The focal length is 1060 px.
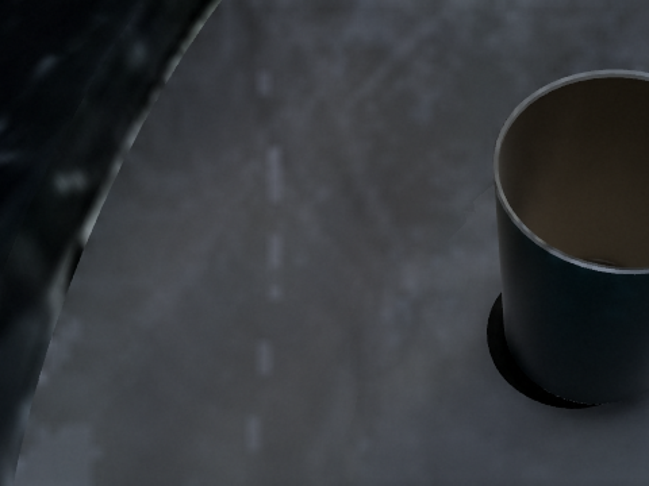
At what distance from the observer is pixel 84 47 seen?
24.4 cm

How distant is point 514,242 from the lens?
31.0 centimetres

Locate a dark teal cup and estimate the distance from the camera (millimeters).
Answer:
[601, 147], 352 millimeters

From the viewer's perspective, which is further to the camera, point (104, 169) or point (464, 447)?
point (464, 447)

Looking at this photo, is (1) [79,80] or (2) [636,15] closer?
(1) [79,80]

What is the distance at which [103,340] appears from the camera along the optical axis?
25.0cm

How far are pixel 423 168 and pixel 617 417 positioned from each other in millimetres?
114

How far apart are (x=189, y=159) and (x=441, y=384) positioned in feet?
0.488

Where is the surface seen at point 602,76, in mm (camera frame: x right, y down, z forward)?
(87, -52, 326)

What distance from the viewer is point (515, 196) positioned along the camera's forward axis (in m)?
0.350

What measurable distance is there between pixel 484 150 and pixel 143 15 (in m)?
0.192

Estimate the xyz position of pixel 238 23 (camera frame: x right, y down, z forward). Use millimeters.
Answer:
(-23, -60, 289)

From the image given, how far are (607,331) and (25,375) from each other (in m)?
0.180

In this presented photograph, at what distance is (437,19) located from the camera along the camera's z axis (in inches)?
14.34

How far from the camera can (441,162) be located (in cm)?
39.8

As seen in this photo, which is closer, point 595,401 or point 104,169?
point 104,169

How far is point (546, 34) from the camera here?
0.404 meters

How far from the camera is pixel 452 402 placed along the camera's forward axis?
38.0cm
